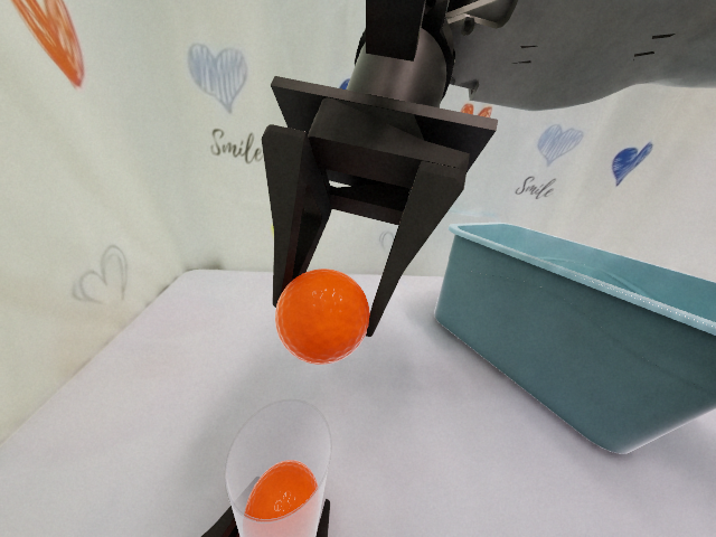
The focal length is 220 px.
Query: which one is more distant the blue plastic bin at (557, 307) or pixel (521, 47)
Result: The blue plastic bin at (557, 307)
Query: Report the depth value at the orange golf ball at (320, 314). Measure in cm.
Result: Roughly 8.1 cm
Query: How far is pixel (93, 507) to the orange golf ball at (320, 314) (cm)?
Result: Roughly 25.7 cm
